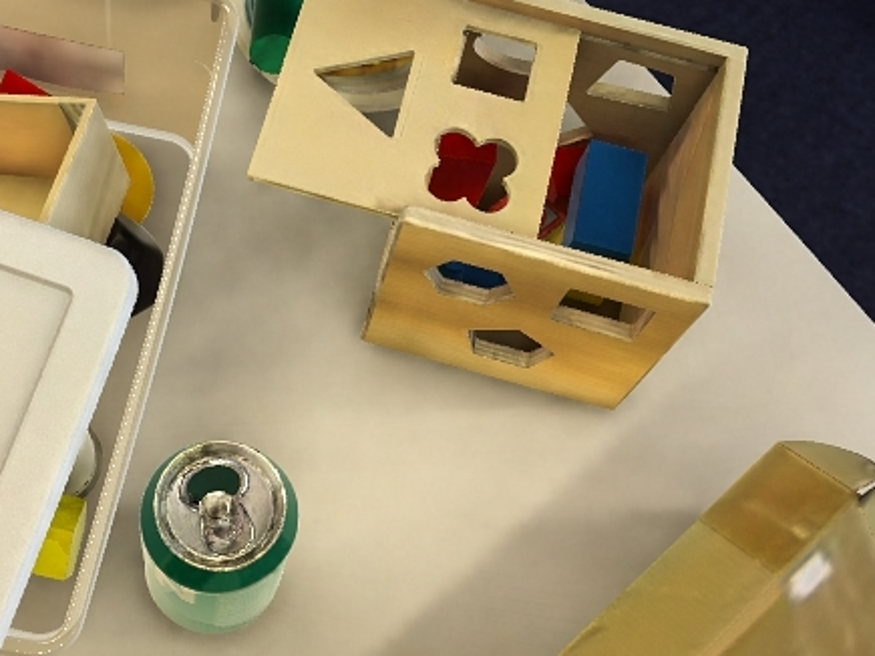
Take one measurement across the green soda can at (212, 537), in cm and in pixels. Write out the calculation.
Actual size ~ 6.3 cm
Edge pixels: (140, 537), (295, 537)
Size in the image = 295 - 140 = 155 px
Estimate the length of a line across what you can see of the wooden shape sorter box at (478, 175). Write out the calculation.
Actual size ~ 20.6 cm
Edge pixels: (265, 119), (719, 239)
Size in the image = sqrt((719 - 265)**2 + (239 - 119)**2) = 470 px
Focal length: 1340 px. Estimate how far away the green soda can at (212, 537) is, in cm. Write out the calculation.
Depth = focal length * actual size / size in the image = 1340 * 6.3 / 155 = 54.5 cm
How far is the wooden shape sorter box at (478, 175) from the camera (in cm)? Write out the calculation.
Depth = focal length * actual size / size in the image = 1340 * 20.6 / 470 = 58.7 cm
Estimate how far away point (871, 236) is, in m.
1.612
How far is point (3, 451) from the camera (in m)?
0.535
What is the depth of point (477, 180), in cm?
68.7
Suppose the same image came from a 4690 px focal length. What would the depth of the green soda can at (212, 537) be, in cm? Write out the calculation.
Depth = focal length * actual size / size in the image = 4690 * 6.3 / 155 = 190.6 cm
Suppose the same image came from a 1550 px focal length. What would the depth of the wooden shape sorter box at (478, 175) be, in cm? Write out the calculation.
Depth = focal length * actual size / size in the image = 1550 * 20.6 / 470 = 67.9 cm
